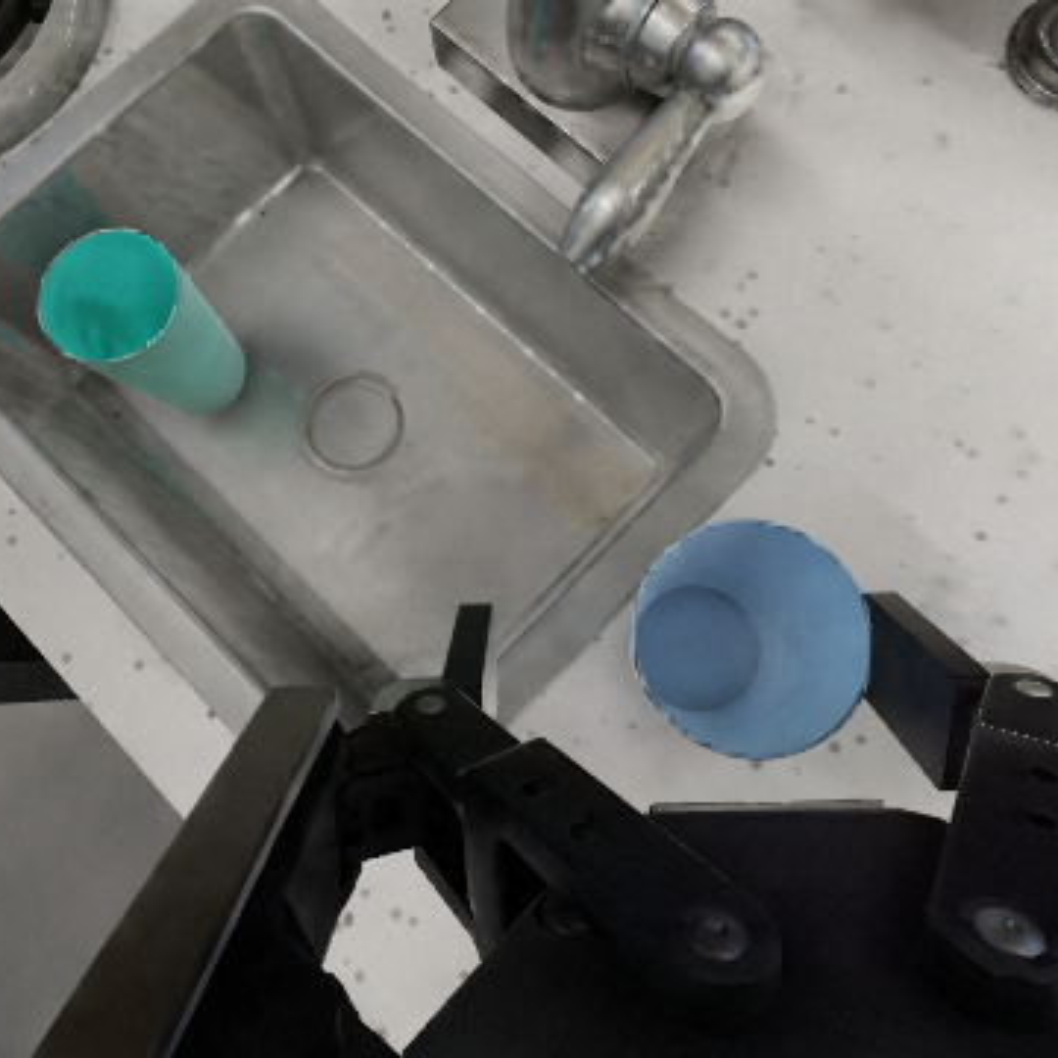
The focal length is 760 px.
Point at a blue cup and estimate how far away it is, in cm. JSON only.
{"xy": [768, 689], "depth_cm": 19.7}
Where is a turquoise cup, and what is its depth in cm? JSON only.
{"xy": [139, 304], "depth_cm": 28.9}
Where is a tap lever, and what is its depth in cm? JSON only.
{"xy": [697, 63], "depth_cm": 19.7}
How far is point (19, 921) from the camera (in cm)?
74.9
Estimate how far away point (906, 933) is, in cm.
7.5
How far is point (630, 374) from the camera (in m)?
0.264
